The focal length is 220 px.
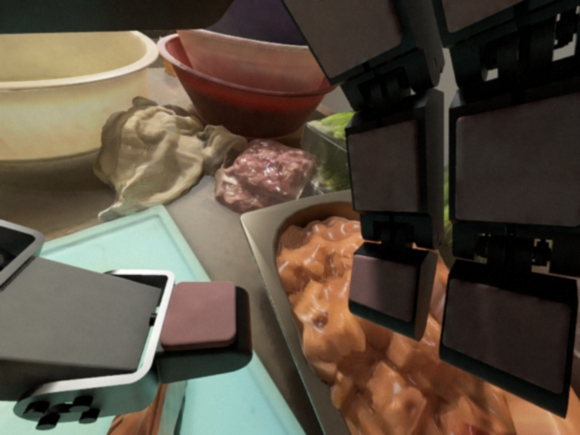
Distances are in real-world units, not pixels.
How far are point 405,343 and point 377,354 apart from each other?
0.02 m

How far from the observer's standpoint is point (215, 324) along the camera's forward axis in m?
0.07

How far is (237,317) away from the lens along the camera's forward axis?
2.92 inches

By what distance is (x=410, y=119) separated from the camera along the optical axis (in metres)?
0.07

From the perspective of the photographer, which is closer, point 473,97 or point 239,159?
point 473,97

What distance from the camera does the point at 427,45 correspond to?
0.07 meters

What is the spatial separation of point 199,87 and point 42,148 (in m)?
0.21

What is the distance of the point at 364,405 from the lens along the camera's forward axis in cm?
13.3

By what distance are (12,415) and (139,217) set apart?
0.17 metres

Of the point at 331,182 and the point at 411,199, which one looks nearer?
the point at 411,199

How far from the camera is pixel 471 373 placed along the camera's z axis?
66 mm

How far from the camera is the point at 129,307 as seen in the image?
2.70 inches

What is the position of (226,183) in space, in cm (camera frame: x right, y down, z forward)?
(-8.8, -4.6, 30.6)

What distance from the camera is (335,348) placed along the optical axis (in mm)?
138

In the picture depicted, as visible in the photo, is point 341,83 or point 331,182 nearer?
point 341,83

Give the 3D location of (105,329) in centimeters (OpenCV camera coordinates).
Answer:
(-5.1, 3.1, 6.1)

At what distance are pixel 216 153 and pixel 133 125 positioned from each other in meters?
0.10
